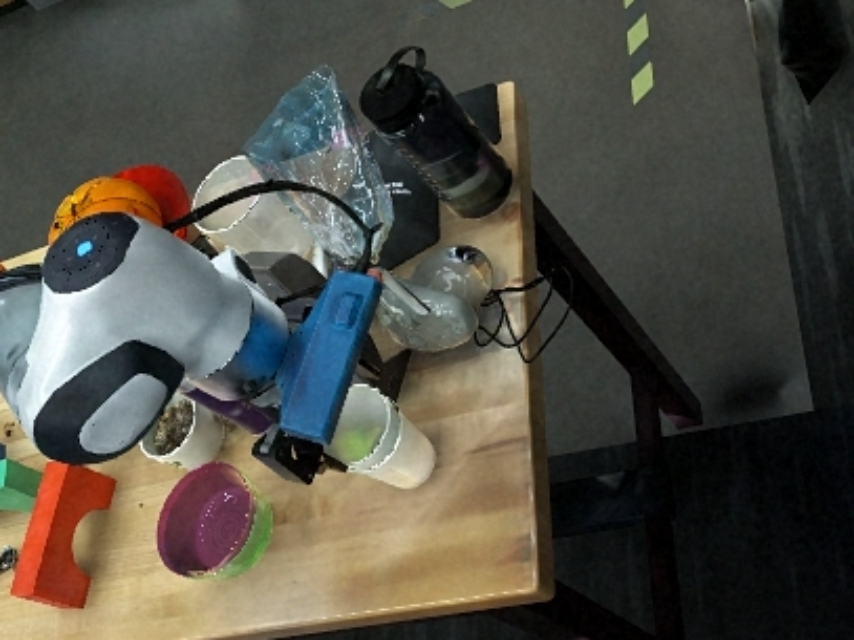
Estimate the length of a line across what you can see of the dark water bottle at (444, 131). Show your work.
True span ≈ 7.7 cm
Edges: (405, 161), (467, 115)
Span in the image = √((467 − 405)² + (161 − 115)²) = 77 px
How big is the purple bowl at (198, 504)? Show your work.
True span ≈ 11.4 cm
Edges: (163, 562), (245, 480)
Span in the image = √((245 − 163)² + (562 − 480)²) = 116 px
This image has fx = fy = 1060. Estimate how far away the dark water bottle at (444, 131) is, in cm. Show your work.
Depth = focal length × true span / span in the image = 1060 × 7.7 / 77 = 106.0 cm
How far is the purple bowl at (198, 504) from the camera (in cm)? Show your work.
Depth = focal length × true span / span in the image = 1060 × 11.4 / 116 = 104.2 cm
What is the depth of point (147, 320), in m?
0.722
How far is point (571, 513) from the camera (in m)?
1.688
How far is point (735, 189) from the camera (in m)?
2.196
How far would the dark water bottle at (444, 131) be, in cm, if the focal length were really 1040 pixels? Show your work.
Depth = focal length × true span / span in the image = 1040 × 7.7 / 77 = 104.0 cm
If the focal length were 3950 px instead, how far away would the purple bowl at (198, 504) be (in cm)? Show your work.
Depth = focal length × true span / span in the image = 3950 × 11.4 / 116 = 388.2 cm
